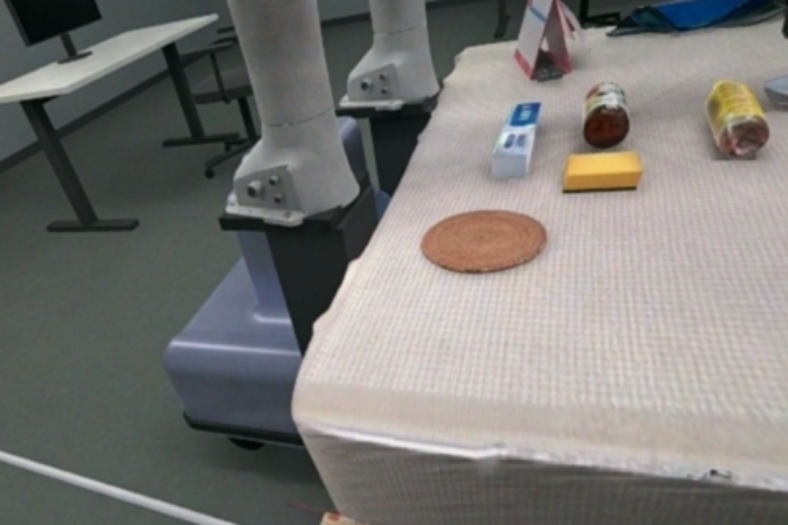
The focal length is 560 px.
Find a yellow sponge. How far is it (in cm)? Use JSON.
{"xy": [581, 169], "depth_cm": 76.8}
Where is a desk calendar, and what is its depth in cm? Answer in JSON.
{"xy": [545, 7], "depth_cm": 114.9}
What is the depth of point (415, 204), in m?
0.85
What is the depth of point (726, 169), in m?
0.74
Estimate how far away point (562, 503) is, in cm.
48.2
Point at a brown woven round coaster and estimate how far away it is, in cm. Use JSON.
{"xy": [464, 250], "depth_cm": 70.9}
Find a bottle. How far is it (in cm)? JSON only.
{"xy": [734, 108], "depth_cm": 75.8}
